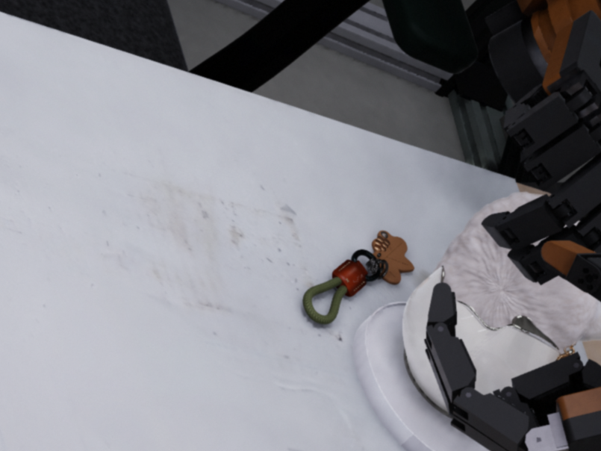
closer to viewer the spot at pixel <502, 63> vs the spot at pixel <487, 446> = spot at pixel <487, 446>
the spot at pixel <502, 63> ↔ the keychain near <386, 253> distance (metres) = 0.20
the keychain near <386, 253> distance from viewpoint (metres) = 2.41
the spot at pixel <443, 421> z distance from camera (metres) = 2.30
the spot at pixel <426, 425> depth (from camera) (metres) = 2.28
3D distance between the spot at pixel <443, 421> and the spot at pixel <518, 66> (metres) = 0.35
